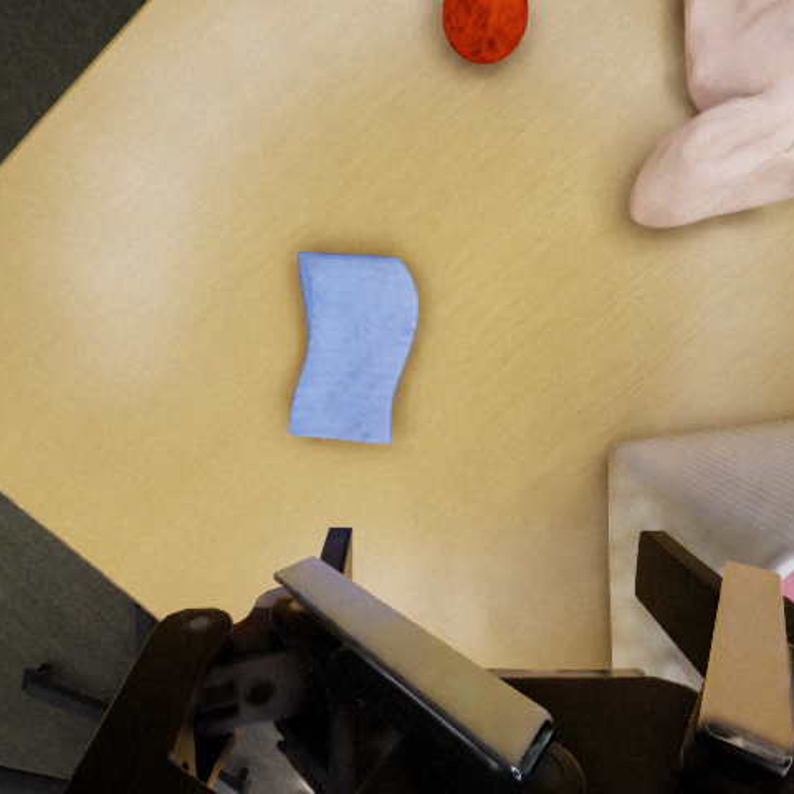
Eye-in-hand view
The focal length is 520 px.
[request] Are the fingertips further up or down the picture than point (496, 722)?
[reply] Up.
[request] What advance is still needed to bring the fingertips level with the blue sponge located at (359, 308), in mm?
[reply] 144 millimeters.
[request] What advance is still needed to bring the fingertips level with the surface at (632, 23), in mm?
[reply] 155 millimeters.
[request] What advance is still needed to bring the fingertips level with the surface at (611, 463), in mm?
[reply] 157 millimeters.
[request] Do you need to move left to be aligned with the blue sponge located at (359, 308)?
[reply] Yes.
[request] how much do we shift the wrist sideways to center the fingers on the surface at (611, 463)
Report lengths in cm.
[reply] 10.7 centimeters to the right.
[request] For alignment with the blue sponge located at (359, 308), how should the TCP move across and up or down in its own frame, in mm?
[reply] 50 millimeters to the left / 74 millimeters up.
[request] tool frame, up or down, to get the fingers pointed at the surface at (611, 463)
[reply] Down.
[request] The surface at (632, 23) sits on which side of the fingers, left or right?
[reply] Right.
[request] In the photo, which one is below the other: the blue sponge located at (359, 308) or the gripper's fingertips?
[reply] The gripper's fingertips.
